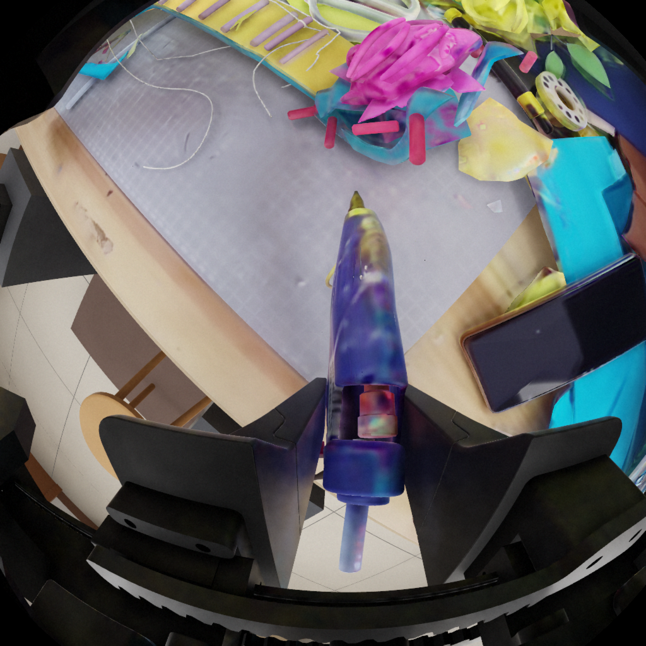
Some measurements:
What's the left-right and up-down distance between where the gripper is pointing and the purple stick at pixel (288, 32)? I need it in cm. Roughly is fine. Write numbers in words. -> Left four centimetres, up twenty-one centimetres.
Find the left/right offset of the black phone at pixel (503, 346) relative to the tips of the gripper. I need it in cm. Roughly is fine. Write numbers in words. -> Right eleven centimetres.
To center the gripper on the round tape spool, go left or right? -> Right.
How far ahead, along the approach direction, is the purple stick at pixel (288, 32) from the gripper fingers? I need it in cm. Roughly is fine. Write numbers in words. -> Seven centimetres.
